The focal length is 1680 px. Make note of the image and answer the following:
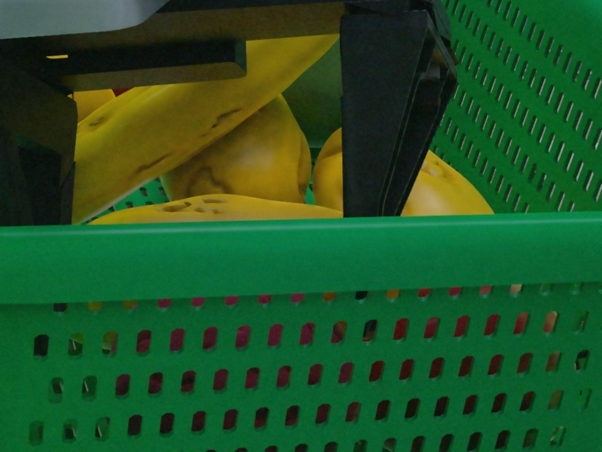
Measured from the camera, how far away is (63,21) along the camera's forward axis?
13.58 inches

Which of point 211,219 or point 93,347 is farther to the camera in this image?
point 211,219

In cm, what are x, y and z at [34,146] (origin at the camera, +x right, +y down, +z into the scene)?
(-7.0, -2.1, 44.3)

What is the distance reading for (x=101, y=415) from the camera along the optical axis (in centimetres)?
37.6

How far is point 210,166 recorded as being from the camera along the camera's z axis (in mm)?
536

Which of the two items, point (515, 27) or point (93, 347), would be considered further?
point (515, 27)

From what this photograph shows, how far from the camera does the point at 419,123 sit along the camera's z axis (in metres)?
0.436

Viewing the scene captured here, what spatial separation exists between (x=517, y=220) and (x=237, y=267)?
0.064 metres

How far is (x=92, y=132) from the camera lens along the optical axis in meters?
0.523

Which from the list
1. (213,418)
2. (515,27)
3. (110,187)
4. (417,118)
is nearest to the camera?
(213,418)

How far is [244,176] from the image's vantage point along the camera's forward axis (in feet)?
1.739

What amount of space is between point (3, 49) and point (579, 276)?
16.2 centimetres

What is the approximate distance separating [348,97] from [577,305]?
0.072 m

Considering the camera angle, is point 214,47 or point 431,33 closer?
point 431,33

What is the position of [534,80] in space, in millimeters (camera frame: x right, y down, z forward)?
(76, -47, 548)

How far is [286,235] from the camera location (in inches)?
13.65

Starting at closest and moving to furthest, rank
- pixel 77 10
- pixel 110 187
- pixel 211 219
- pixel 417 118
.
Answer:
pixel 77 10 < pixel 417 118 < pixel 211 219 < pixel 110 187

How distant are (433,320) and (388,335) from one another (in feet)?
0.163

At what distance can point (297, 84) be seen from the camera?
0.623 metres

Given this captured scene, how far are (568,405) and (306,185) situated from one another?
16.9 centimetres

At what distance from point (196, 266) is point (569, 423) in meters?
0.122

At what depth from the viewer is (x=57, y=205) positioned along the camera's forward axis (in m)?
0.448

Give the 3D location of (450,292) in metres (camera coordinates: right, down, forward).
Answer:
(0.039, 0.017, 0.436)
